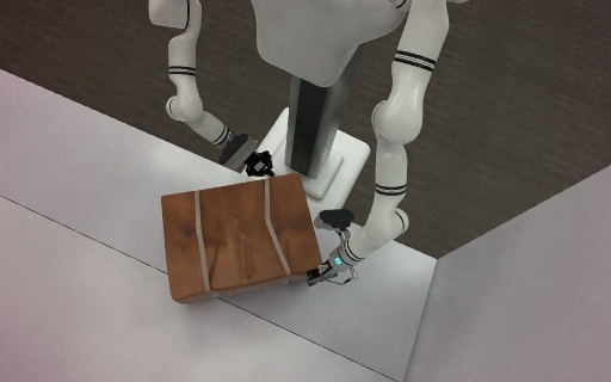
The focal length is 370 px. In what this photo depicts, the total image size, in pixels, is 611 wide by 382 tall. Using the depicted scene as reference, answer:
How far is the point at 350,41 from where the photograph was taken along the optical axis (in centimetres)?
72.2

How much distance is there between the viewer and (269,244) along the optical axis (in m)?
0.982

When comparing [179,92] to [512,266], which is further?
[179,92]

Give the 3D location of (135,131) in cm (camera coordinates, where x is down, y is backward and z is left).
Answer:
(-19.9, -124.8, 57.3)

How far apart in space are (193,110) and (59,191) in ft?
2.044

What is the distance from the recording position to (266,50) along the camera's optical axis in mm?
832

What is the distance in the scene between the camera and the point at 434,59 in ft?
2.025

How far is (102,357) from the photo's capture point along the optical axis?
0.975 metres

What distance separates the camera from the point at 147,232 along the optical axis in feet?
3.664

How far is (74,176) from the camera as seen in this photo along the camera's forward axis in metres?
1.166

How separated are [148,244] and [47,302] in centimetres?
29.6

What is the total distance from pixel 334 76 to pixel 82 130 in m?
0.903

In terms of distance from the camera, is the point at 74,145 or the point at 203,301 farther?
the point at 74,145

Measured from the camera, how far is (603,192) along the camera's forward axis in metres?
0.564

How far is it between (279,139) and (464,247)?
1065mm

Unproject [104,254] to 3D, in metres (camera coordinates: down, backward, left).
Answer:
(0.186, -1.079, 0.586)

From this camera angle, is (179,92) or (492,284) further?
(179,92)
